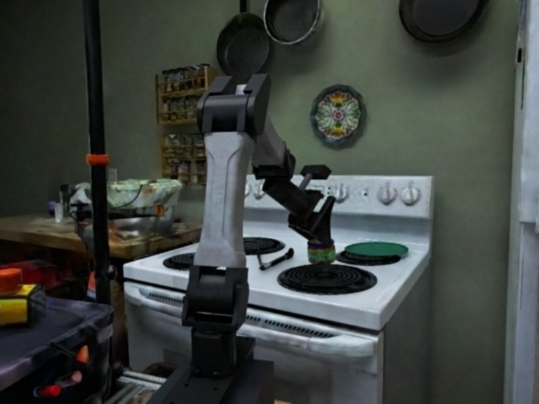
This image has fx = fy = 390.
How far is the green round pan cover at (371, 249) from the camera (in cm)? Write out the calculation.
True span ≈ 19.2 cm
Opposite edges: (344, 249), (408, 249)
Apparent span = 408 − 344 = 64 px
Distance from the camera = focal length × true span / apparent span = 390 × 19.2 / 64 = 117.0 cm
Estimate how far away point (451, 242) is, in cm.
132.1
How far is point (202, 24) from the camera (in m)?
1.75
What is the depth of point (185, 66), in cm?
182.6
